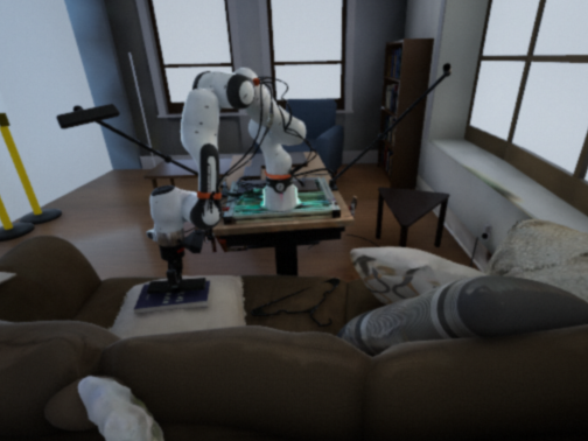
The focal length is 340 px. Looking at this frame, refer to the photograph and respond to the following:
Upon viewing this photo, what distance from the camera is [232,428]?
635 millimetres

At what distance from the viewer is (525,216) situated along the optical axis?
184.6 centimetres

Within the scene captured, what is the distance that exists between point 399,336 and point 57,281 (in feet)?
4.053

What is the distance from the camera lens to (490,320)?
0.638 metres

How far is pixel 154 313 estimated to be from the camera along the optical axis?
44.27 inches

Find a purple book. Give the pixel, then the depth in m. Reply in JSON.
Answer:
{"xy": [166, 303], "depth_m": 1.137}

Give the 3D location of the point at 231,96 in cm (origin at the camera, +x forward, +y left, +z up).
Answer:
(105.9, 18.7, 37.8)

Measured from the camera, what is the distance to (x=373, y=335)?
99.7 centimetres

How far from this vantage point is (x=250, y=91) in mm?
1077

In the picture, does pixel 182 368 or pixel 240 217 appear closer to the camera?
pixel 182 368

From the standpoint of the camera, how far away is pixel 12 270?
120.5cm

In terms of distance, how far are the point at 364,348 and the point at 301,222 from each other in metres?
0.610

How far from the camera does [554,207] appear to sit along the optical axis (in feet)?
6.008

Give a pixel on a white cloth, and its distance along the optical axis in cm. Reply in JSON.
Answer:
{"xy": [127, 436], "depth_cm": 51.7}

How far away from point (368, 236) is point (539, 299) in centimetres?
218.5

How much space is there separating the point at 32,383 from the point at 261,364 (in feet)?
1.327

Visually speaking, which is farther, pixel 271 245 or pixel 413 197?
pixel 413 197

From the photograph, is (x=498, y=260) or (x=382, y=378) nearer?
(x=382, y=378)

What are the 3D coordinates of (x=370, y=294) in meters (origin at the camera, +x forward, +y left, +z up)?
(1.397, -0.317, -0.305)
